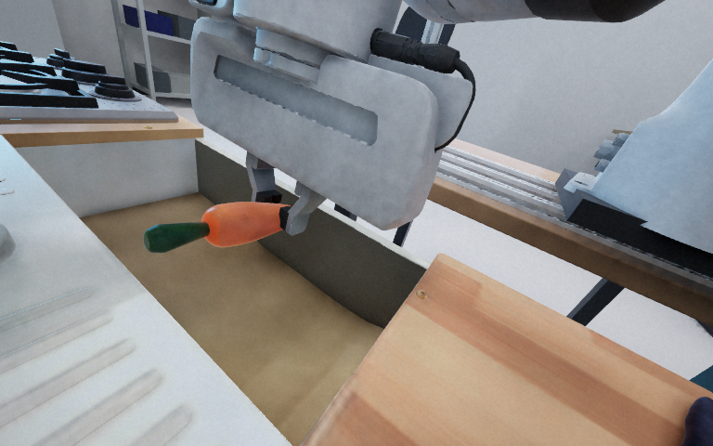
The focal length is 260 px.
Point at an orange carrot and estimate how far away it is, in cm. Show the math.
Position in the image: (228, 231)
Edges: (214, 205), (219, 246)
Apparent size = sqrt((219 - 214)^2 + (246 - 205)^2) = 41 px
Real size ≈ 2.6 cm
Depth = focal length * real size / apparent size = 260 * 2.6 / 41 = 16.5 cm
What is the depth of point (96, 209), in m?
0.278
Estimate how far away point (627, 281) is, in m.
0.272
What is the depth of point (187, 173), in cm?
34.0
